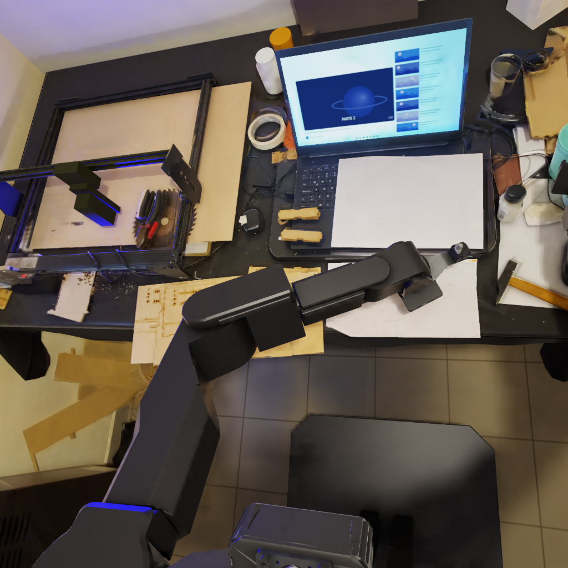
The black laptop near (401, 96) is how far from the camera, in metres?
About 0.861 m
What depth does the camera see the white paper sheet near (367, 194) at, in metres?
About 0.930 m
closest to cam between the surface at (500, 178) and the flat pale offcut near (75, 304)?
The surface at (500, 178)
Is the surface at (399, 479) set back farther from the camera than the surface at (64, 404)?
No
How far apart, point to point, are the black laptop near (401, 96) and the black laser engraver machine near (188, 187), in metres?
About 0.509 m
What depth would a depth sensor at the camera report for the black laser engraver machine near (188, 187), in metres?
About 1.010 m
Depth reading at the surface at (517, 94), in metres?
About 0.943 m
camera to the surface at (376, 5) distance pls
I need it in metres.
About 1.055 m
